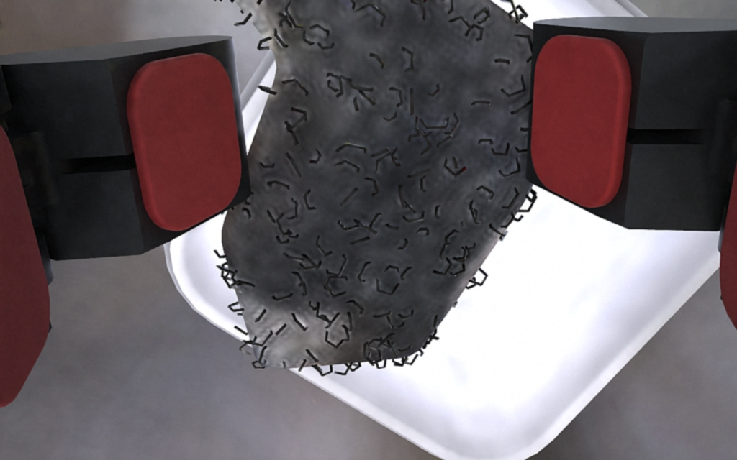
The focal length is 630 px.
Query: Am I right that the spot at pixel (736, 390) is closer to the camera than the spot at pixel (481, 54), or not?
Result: no
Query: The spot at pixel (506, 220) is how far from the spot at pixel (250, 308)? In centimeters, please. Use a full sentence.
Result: The spot at pixel (506, 220) lies at a distance from the spot at pixel (250, 308) of about 7.3 centimetres.
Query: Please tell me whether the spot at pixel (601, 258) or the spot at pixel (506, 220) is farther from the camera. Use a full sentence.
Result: Of the spot at pixel (601, 258) and the spot at pixel (506, 220), the more distant from the viewpoint is the spot at pixel (601, 258).
